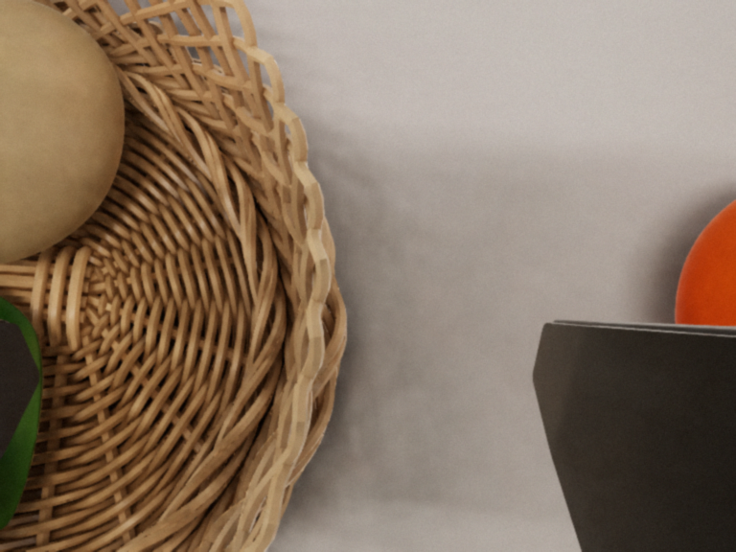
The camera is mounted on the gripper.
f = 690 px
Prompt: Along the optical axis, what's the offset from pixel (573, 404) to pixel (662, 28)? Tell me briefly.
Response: Approximately 132 millimetres.

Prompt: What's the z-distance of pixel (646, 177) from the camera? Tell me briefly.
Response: 207 millimetres, roughly.

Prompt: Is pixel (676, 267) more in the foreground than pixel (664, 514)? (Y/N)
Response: N

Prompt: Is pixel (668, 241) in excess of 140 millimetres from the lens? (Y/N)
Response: Y

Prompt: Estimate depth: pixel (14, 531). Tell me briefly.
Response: 196 millimetres from the camera.

